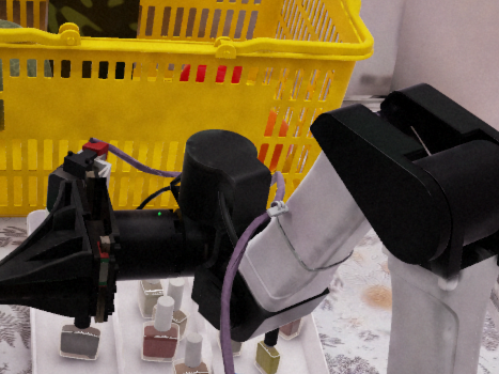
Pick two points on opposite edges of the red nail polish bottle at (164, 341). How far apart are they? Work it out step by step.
True size ≈ 3.5 cm
Endpoints: (141, 341), (179, 341)
Apparent size = 179 − 141 = 38 px
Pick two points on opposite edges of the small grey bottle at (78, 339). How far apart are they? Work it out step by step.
True size ≈ 3.9 cm
Endpoints: (58, 337), (101, 342)
Apparent size = √((101 − 58)² + (342 − 337)²) = 43 px
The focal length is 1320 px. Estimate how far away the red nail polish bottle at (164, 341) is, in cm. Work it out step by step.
Depth = focal length × true size ÷ apparent size = 1320 × 3.5 ÷ 38 = 121.6 cm
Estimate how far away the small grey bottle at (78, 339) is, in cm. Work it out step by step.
Depth = focal length × true size ÷ apparent size = 1320 × 3.9 ÷ 43 = 119.7 cm
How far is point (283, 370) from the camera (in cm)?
125.1
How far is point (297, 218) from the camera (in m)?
0.950
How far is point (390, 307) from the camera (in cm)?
135.8
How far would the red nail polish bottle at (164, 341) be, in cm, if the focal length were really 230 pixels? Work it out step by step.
Depth = focal length × true size ÷ apparent size = 230 × 3.5 ÷ 38 = 21.2 cm
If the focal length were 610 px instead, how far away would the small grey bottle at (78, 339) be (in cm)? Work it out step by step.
Depth = focal length × true size ÷ apparent size = 610 × 3.9 ÷ 43 = 55.3 cm
